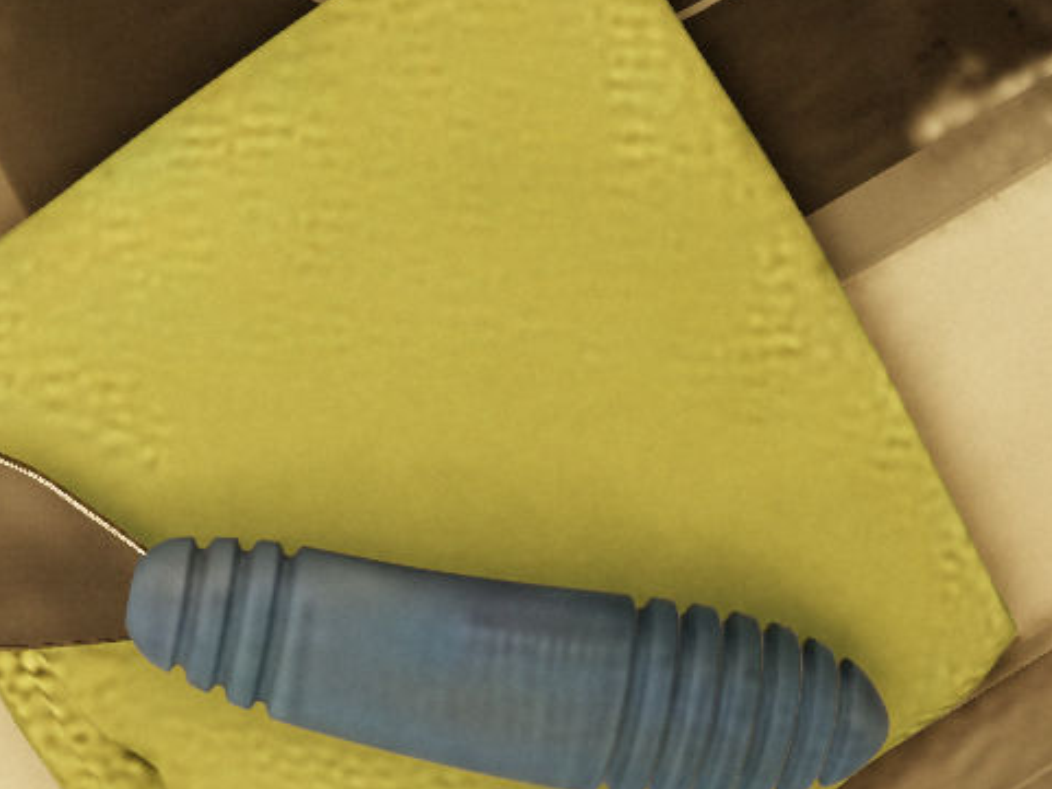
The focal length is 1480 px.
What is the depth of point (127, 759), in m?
0.165
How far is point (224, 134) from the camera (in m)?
0.169
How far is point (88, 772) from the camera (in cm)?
16.6
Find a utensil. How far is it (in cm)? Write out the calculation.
Position in the image: (510, 685)
Endpoints: (347, 740), (388, 562)
Span in pixels = √((388 - 347)² + (740 - 562)²) = 183 px
True span ≈ 1.9 cm
Depth = focal length · true span / span in pixels = 1480 · 1.9 / 183 = 15.4 cm
